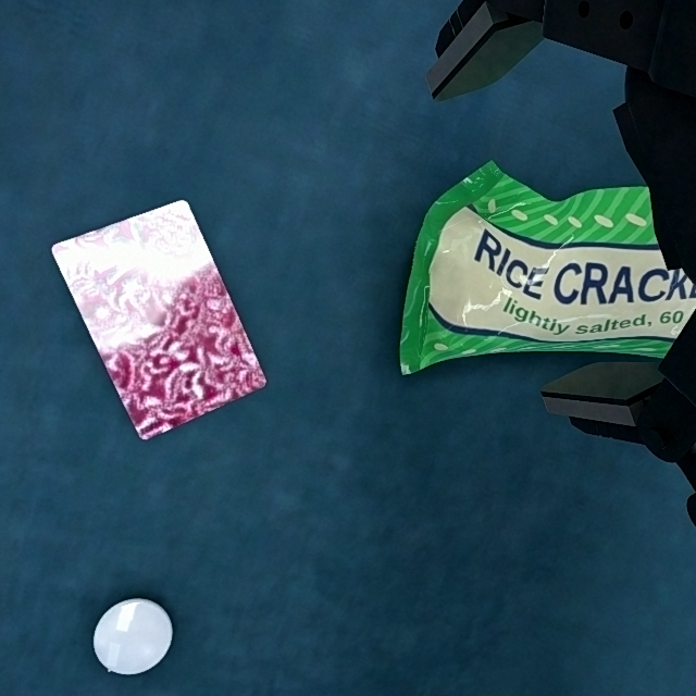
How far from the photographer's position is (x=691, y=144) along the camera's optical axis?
0.092 metres

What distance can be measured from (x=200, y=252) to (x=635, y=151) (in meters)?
0.176

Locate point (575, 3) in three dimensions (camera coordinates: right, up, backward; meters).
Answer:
(0.037, 0.056, -0.094)

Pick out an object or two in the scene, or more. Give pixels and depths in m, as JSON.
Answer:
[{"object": "white disc", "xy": [140, 626], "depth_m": 0.224}, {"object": "pink marbled card", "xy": [162, 363], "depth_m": 0.234}]

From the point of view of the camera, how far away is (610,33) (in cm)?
9.1

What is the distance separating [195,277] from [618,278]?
177 millimetres

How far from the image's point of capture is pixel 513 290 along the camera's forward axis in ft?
0.780

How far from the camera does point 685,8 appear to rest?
7.6cm

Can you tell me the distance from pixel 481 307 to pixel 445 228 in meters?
0.039

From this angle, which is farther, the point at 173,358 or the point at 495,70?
the point at 173,358

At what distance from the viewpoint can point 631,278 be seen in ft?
0.807

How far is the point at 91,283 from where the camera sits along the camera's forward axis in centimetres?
22.7

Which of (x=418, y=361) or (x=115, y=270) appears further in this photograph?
(x=418, y=361)

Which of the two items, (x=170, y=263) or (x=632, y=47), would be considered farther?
(x=170, y=263)

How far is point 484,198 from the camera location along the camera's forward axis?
0.801ft

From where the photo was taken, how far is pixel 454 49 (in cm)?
13.9

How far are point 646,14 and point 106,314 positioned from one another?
0.203 m

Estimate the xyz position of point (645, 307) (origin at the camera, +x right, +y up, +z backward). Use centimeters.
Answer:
(12.7, 1.7, -24.8)
